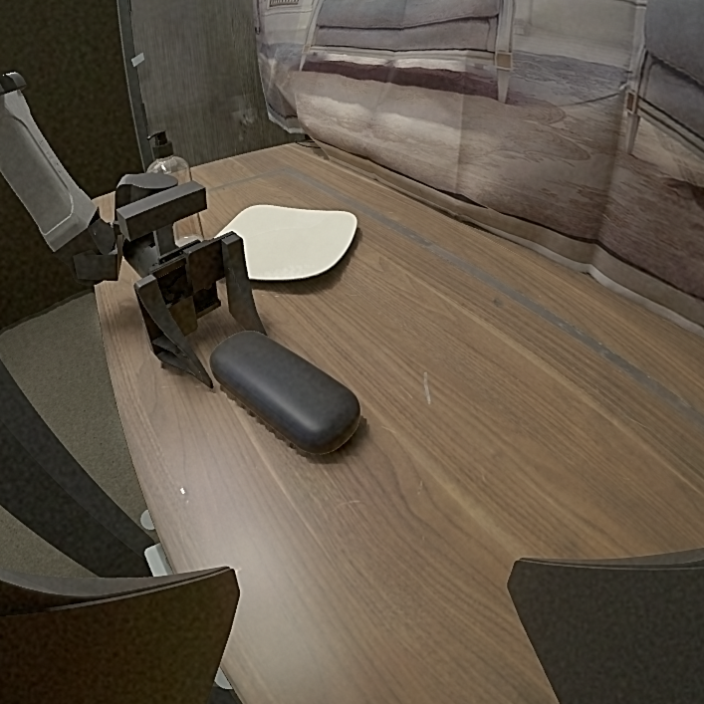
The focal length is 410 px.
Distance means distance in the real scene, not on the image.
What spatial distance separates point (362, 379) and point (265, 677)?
10.95 inches

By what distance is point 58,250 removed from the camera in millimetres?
361

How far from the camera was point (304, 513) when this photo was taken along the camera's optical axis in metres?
0.299

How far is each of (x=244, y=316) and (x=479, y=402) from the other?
0.259 meters

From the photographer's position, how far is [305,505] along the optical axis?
30.5 centimetres

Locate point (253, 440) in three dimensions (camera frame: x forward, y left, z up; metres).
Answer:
(0.348, 0.086, -0.079)

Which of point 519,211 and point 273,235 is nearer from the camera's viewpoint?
point 519,211

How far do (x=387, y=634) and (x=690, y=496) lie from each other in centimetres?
29.2

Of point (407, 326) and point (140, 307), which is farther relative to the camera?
point (407, 326)

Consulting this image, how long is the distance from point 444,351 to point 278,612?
11.74 inches

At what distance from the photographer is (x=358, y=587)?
0.256 metres

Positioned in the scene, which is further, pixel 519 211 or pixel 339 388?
pixel 519 211

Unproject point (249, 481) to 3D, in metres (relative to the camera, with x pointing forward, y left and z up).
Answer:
(0.319, 0.083, -0.108)

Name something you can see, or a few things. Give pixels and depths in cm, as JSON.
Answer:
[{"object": "white plate", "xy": [296, 247], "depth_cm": 58.1}, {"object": "glasses case", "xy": [321, 402], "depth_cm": 33.2}]

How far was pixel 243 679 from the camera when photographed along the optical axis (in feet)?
0.669

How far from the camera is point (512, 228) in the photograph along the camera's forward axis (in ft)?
1.891

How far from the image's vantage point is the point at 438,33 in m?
0.494

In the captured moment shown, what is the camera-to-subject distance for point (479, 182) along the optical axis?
22.04 inches
